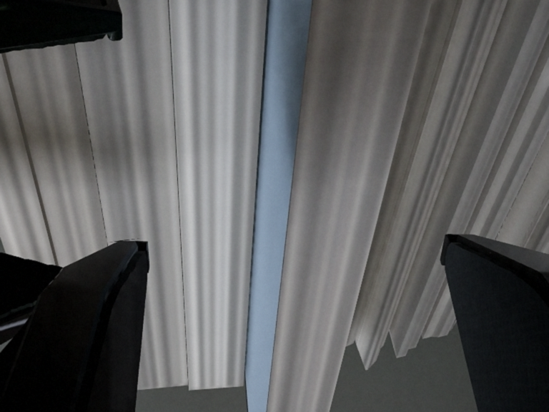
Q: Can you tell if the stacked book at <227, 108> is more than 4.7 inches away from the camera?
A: Yep.
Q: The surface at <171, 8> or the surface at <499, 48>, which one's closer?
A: The surface at <171, 8>.
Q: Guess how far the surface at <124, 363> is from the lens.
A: 3.3 inches.
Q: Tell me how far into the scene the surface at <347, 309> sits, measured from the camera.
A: 5.4 inches.
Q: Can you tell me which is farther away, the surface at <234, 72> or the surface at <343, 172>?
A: The surface at <234, 72>.
